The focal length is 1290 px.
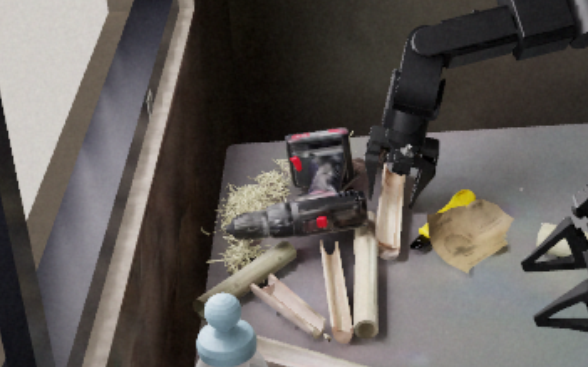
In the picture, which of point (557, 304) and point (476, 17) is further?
point (476, 17)

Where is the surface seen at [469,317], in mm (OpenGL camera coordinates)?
(226, -173, -1659)

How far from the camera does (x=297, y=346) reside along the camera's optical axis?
1637mm

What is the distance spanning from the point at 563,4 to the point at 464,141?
33.2 centimetres

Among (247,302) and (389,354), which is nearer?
(389,354)

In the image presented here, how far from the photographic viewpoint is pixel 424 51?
1.791 meters

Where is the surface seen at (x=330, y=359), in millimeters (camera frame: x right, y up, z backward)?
(45, -213, -1573)

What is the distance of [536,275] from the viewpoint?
5.662ft

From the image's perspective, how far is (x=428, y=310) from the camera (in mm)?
1678

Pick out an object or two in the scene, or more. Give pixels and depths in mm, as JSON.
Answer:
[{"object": "split bamboo trough", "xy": [387, 206], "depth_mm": 1894}, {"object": "black cordless drill", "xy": [310, 211], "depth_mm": 1762}, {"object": "tan sandpaper sheet", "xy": [471, 235], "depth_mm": 1812}]

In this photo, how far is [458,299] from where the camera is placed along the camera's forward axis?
169.5 centimetres

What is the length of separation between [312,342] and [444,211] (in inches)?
11.92

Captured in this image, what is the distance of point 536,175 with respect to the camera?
6.399 ft

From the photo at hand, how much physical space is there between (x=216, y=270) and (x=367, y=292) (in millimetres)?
237

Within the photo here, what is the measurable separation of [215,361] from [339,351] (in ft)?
0.964

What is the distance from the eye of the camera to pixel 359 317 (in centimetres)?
163.1

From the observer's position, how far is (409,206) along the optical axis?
6.173 ft

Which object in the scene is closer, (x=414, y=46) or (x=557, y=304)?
(x=557, y=304)
